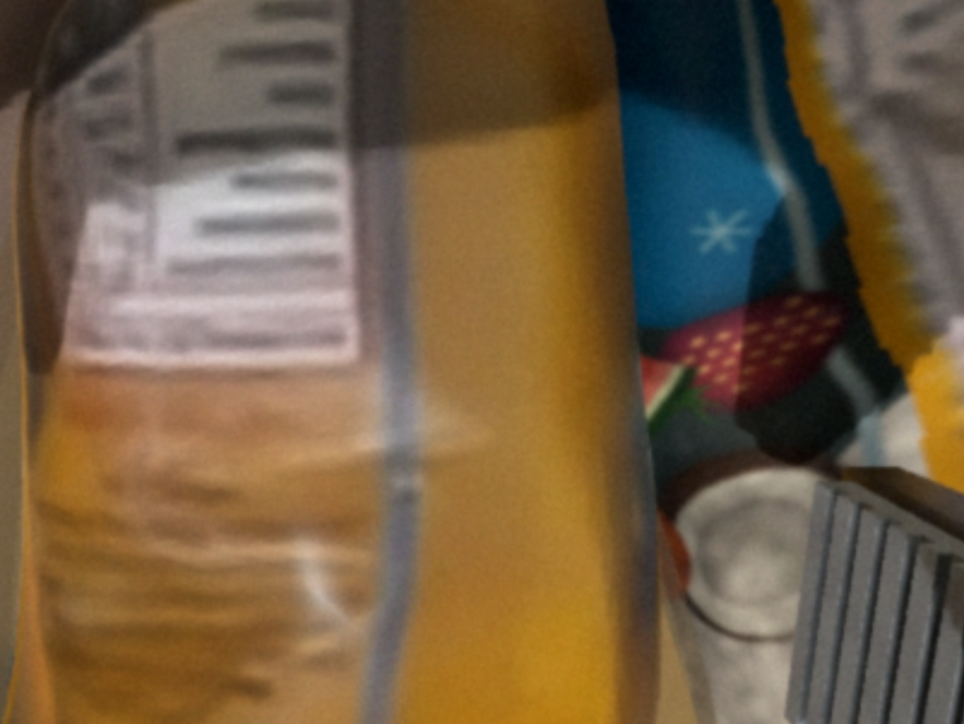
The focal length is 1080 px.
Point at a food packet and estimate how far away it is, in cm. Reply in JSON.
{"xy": [407, 583], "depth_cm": 12.7}
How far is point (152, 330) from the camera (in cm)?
12.5
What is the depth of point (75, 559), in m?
0.136
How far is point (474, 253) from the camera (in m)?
0.120
